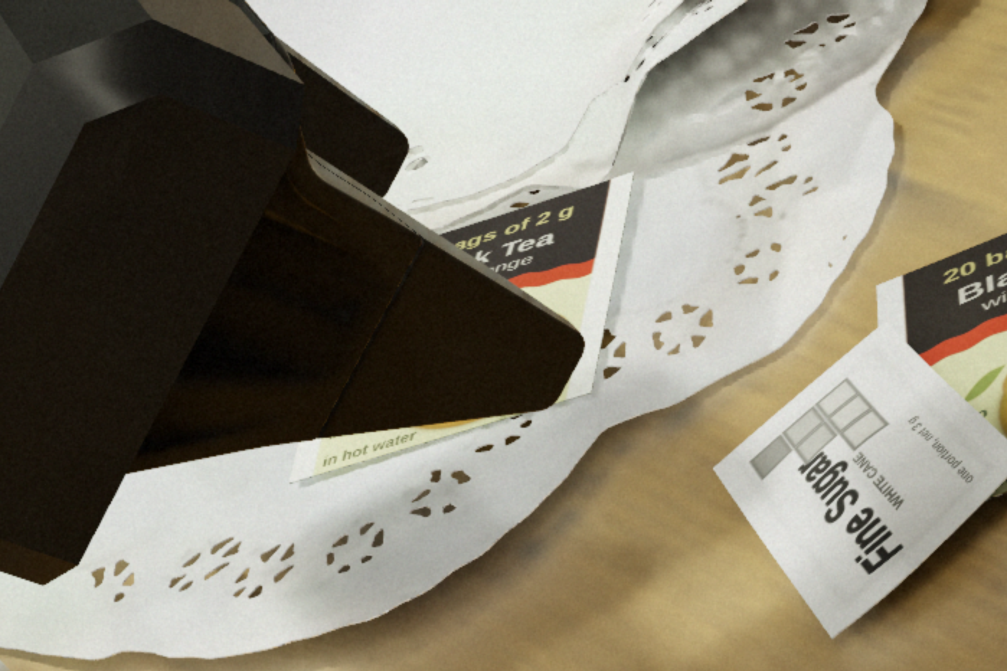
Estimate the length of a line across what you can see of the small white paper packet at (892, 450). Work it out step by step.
Actual size ~ 3.6 cm
Edge pixels: (772, 555), (959, 394)
Size in pixels = sqrt((959 - 772)**2 + (555 - 394)**2) = 247 px
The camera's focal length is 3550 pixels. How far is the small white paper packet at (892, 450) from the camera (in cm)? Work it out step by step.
Distance = focal length * actual size / size in pixels = 3550 * 3.6 / 247 = 51.7 cm
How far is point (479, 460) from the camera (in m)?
0.569
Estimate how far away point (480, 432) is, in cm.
57.6
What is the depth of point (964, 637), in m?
0.493
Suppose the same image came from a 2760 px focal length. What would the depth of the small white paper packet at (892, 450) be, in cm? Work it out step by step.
Distance = focal length * actual size / size in pixels = 2760 * 3.6 / 247 = 40.2 cm
